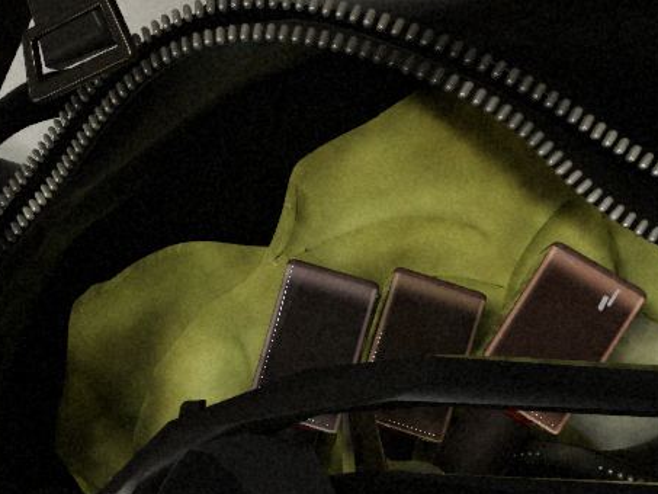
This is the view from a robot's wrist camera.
How far must the end effector move forward until its tips are level with the surface at x=430, y=259? Reply in plain English. Answer: Something like 60 mm.
Describe the move, relative to the hand, that would put the fingertips at the surface at x=13, y=98. Reply in plain English. Answer: You'd move 63 mm left, 84 mm up and 11 mm forward.
Looking at the image, is the surface at x=430, y=259 situated on the gripper's left or right? Reply in plain English. Answer: Right, no doubt.
